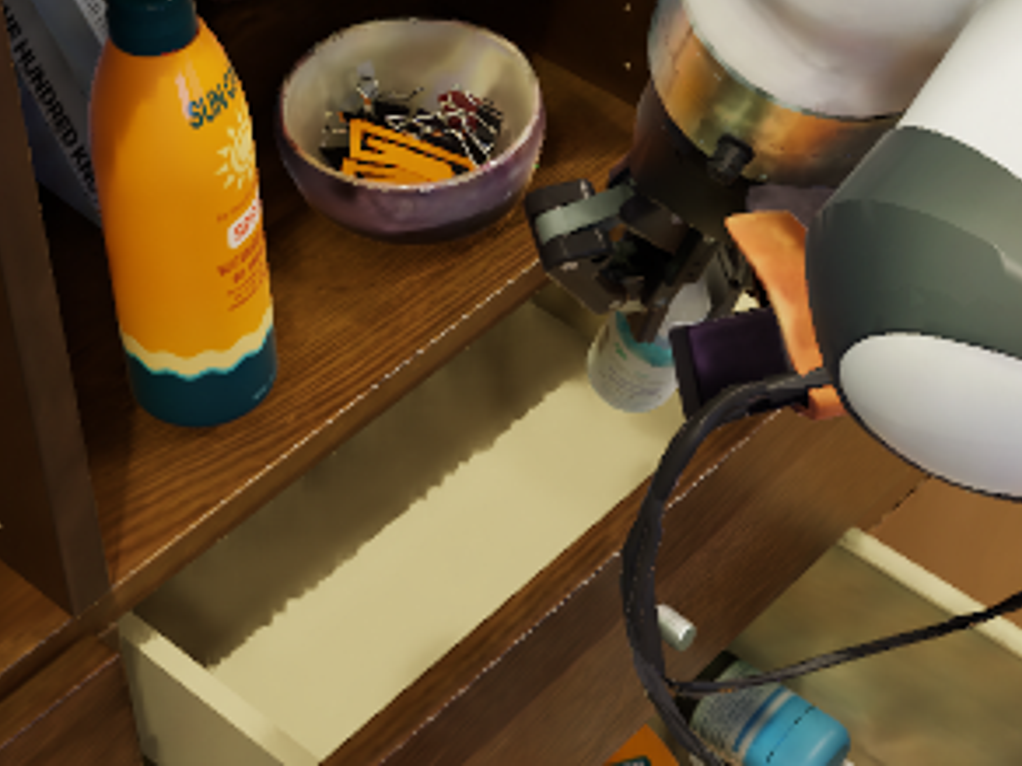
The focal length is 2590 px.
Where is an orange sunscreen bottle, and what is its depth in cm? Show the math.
Location: (162, 257)
Opposite edges: (105, 237), (262, 214)
Apparent size = sqrt((262 - 105)**2 + (237 - 214)**2) = 159 px
Actual size ~ 5.7 cm
Depth = focal length * actual size / apparent size = 2590 * 5.7 / 159 = 92.8 cm
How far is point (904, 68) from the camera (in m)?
0.692
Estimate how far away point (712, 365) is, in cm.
72.0
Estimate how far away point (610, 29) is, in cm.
112.4
